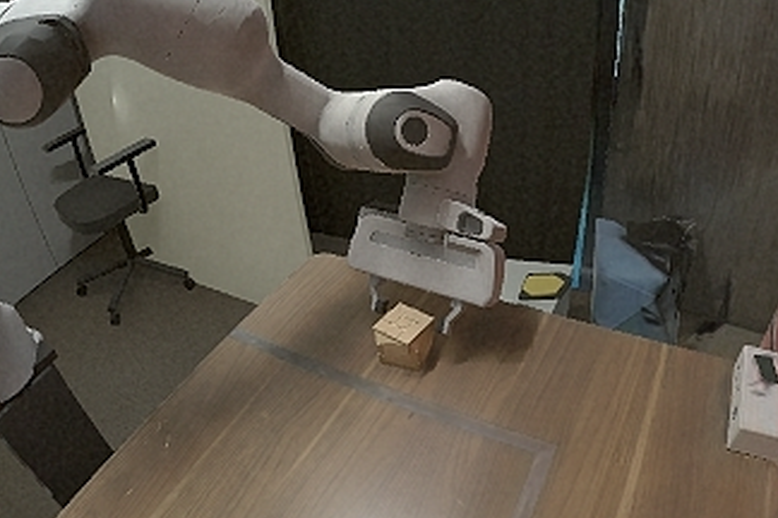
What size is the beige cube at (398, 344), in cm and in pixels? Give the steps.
True size ≈ 7.8 cm
Edge pixels: (390, 366), (413, 309)
Size in pixels = sqrt((413 - 390)^2 + (366 - 309)^2) = 61 px
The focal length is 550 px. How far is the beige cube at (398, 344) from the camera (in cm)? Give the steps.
Distance = focal length * true size / size in pixels = 550 * 7.8 / 61 = 70.3 cm
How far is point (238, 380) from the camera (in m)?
0.668
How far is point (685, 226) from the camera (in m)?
1.714
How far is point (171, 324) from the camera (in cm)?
203.0
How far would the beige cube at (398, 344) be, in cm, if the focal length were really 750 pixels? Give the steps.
Distance = focal length * true size / size in pixels = 750 * 7.8 / 61 = 95.9 cm
